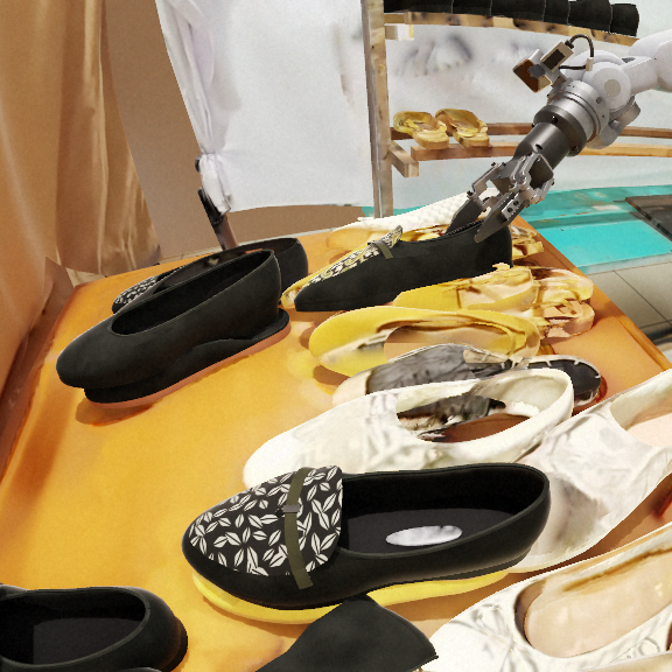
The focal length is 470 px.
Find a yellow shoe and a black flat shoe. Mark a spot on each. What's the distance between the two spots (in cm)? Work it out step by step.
Yellow shoe: at (357, 337), depth ≈ 41.0 cm
Black flat shoe: at (295, 557), depth ≈ 22.0 cm
Gap in the image plane ≈ 11.6 cm
Depth gap = 41.0 − 22.0 = 19.0 cm
Distance = √(gap in the image plane² + depth gap²) = √(11.6² + 19.0²) = 22.3 cm
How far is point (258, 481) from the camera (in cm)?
32.1
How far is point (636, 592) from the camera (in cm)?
24.2
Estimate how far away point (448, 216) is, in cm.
57.0
